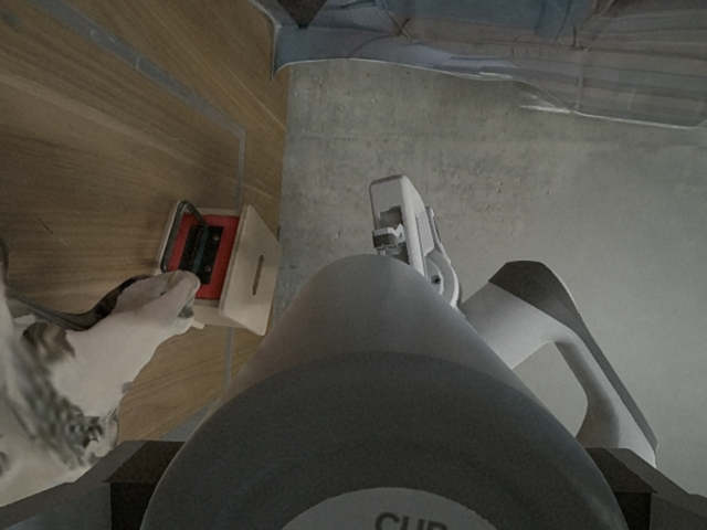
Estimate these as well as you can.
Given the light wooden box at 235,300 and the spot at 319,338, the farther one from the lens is the light wooden box at 235,300.
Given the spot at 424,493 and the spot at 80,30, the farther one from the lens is the spot at 80,30.
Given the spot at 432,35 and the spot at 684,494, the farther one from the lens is the spot at 432,35.
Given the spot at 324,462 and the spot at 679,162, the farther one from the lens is the spot at 679,162.
